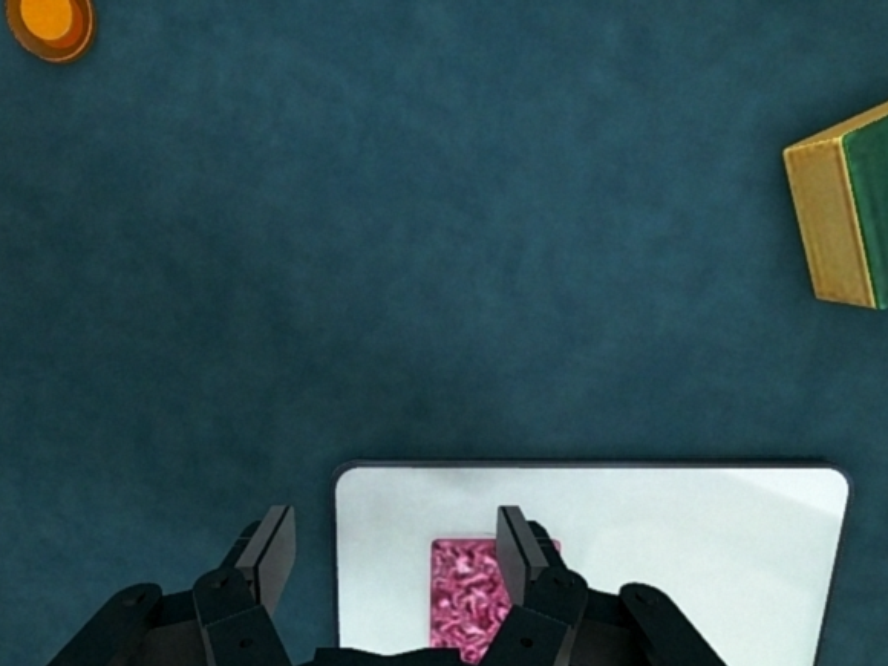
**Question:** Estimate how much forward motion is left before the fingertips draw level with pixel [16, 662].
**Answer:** 38 mm

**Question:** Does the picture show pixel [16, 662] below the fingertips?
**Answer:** Yes

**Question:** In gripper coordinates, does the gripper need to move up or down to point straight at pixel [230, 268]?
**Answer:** Up

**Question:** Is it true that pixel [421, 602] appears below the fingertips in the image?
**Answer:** Yes

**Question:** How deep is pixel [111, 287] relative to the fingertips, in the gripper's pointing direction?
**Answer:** 38 mm

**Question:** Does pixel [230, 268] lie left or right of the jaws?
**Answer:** Left

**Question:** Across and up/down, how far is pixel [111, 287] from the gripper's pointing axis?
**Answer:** Left by 117 mm; up by 85 mm

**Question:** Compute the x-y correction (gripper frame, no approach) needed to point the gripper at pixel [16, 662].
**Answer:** Left by 185 mm; down by 94 mm

